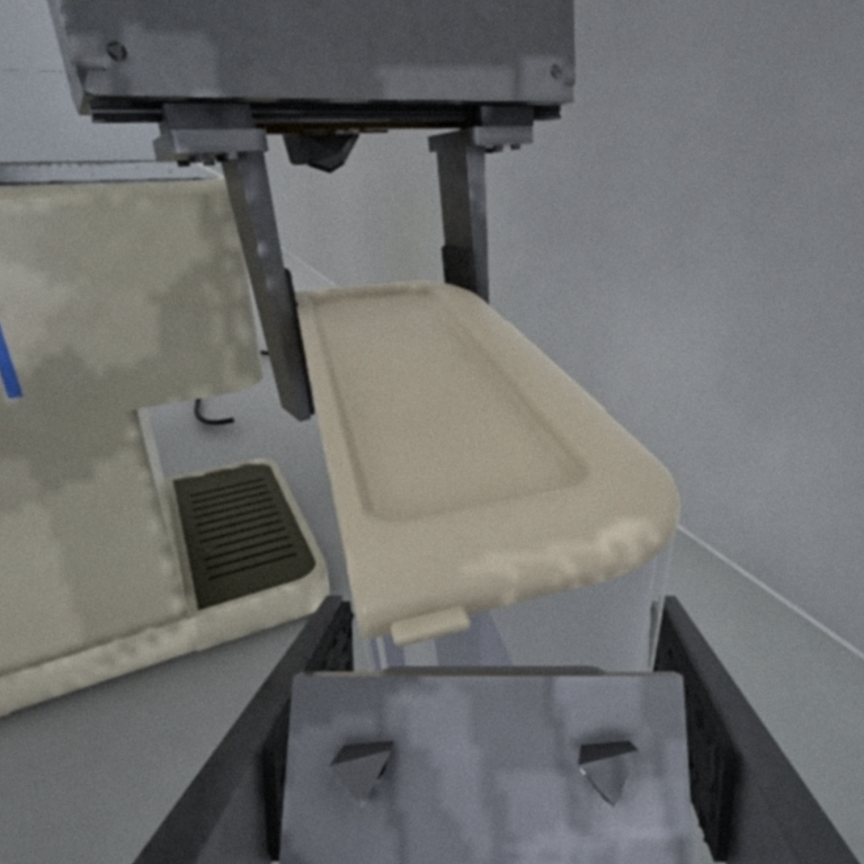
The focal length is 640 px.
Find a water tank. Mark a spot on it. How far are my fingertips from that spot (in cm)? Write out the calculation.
Where the fingertips would meet: at (500, 643), depth: about 15.5 cm
Water tank: at (490, 511), depth: about 11.4 cm
Ahead = object depth - fingertip depth = 11.4 - 15.5 = -4.1 cm
Right of the fingertips: about -0.1 cm
Down from the fingertips: about -3.7 cm
Total distance = sqrt(ahead^2 + right^2 + down^2) = sqrt((-4.1)^2 + (-0.1)^2 + (-3.7)^2) = 5.5 cm
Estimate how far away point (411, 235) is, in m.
0.92
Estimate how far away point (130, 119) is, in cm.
17.8
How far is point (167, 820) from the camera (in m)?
0.09
